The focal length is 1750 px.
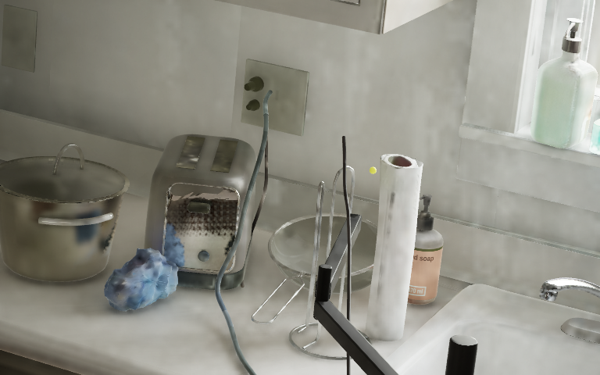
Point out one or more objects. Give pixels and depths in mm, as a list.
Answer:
- faucet spout (558,284): 2485 mm
- soap pump bottle (561,76): 2701 mm
- steel pot (83,238): 2689 mm
- crumpled blue cloth (133,291): 2614 mm
- white paper towel roll (399,183): 2535 mm
- sink fixture (591,327): 2695 mm

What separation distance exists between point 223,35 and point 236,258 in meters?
0.453

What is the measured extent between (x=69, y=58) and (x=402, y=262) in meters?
0.874

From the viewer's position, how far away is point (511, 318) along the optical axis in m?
2.734

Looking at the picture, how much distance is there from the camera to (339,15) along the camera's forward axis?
2.524 meters

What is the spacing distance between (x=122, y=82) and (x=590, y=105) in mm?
857

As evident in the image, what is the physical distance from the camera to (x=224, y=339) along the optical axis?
258.0 centimetres

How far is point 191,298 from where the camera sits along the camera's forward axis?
8.899ft

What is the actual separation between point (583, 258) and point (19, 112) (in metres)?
1.095

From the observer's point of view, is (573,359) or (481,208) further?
(481,208)

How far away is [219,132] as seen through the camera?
3.055m

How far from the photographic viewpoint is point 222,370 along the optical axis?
247.9 centimetres

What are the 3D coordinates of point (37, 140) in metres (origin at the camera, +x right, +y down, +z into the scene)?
(-0.481, -0.087, 3.212)

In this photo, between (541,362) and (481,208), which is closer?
(541,362)

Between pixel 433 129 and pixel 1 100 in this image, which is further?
pixel 1 100

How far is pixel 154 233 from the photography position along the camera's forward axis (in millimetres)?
2733

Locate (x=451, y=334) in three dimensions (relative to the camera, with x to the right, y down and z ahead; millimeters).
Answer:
(229, 223, 2655)

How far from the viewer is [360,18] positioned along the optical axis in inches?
98.84
